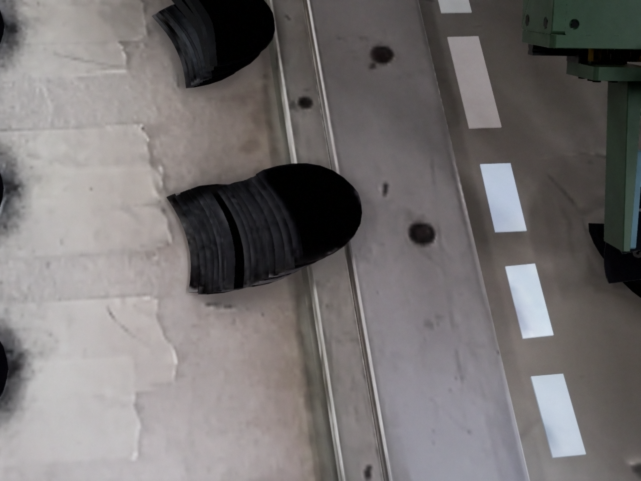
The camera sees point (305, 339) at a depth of 57cm.
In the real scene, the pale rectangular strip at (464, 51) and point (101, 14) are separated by 20cm, point to point.
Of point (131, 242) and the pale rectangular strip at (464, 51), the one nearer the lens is point (131, 242).
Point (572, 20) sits 54cm from the camera.
